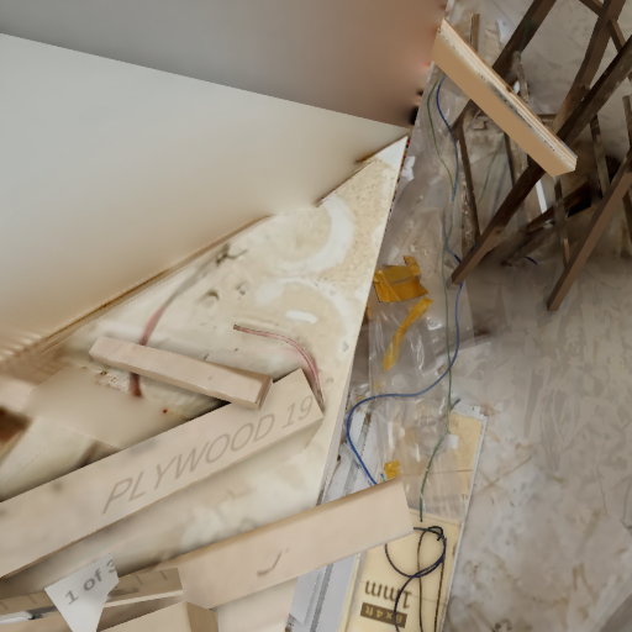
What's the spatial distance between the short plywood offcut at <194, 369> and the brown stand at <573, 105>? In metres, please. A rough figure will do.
1.5

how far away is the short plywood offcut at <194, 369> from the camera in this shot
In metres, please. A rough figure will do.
0.6

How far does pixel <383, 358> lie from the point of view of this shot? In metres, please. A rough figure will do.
1.9

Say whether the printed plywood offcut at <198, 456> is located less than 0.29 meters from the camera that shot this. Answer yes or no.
No.

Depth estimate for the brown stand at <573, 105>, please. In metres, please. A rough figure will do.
1.8

